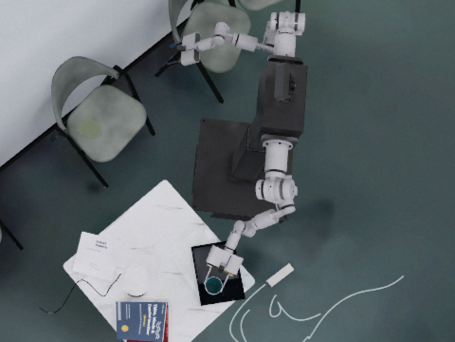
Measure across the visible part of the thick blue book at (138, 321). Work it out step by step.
Real size ~ 23.5 cm
Endpoints: (116, 321), (164, 322)
Size in pixels = sqrt((164 - 116)**2 + (322 - 321)**2) = 48 px
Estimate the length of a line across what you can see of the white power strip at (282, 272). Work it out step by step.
Real size ~ 18.4 cm
Endpoints: (268, 284), (291, 266)
Size in pixels = sqrt((291 - 268)**2 + (284 - 266)**2) = 29 px
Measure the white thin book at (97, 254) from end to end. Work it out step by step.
Real size ~ 20.7 cm
Endpoints: (92, 276), (102, 236)
Size in pixels = sqrt((102 - 92)**2 + (276 - 236)**2) = 41 px
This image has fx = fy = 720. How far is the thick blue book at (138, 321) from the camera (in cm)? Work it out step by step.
Depth = focal length * real size / size in pixels = 720 * 23.5 / 48 = 352.5 cm
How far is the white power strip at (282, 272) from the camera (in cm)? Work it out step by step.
Depth = focal length * real size / size in pixels = 720 * 18.4 / 29 = 456.8 cm
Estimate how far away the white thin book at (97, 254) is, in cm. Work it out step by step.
Depth = focal length * real size / size in pixels = 720 * 20.7 / 41 = 363.5 cm
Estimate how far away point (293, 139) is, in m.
3.052
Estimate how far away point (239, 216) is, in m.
4.346
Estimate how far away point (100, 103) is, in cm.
420.1
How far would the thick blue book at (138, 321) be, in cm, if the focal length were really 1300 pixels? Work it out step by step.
Depth = focal length * real size / size in pixels = 1300 * 23.5 / 48 = 636.5 cm
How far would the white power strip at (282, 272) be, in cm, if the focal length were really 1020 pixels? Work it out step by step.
Depth = focal length * real size / size in pixels = 1020 * 18.4 / 29 = 647.2 cm
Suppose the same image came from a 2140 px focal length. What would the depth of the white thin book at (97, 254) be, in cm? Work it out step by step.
Depth = focal length * real size / size in pixels = 2140 * 20.7 / 41 = 1080.4 cm
